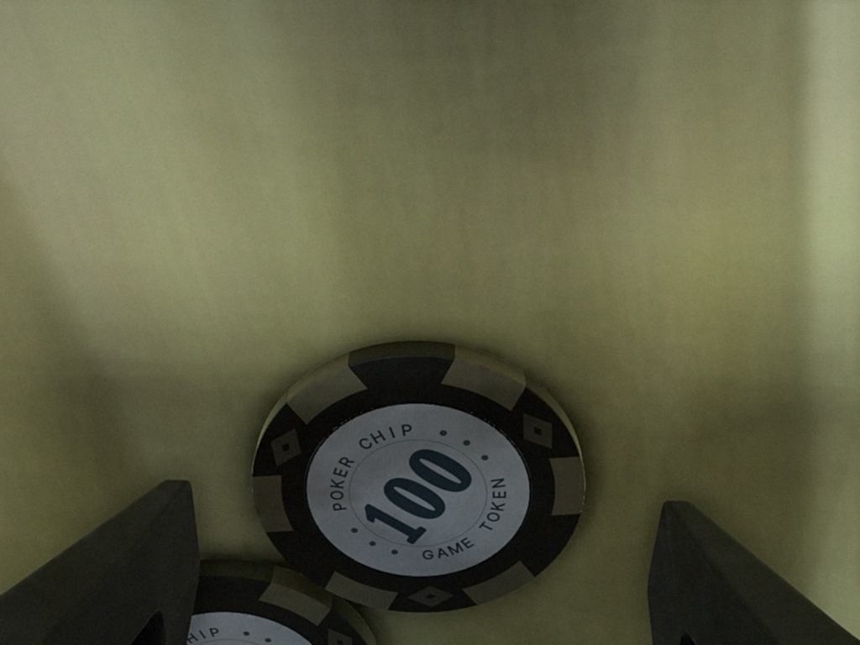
sideways offset of the point at <762, 356> from fingertips	38 mm right.
fingertips to the point at <762, 356> along approach axis	9 mm.
jaw tips to the point at <307, 105> forward along the approach axis	8 mm.
shift to point the fingers at the point at <307, 105>	12 mm left, 48 mm up.
the point at <167, 296> left-right relation to gripper	Left.
wrist cam up-down from the gripper's centerline to the point at <762, 356>	19 mm up.
the point at <167, 296> camera depth	108 mm.
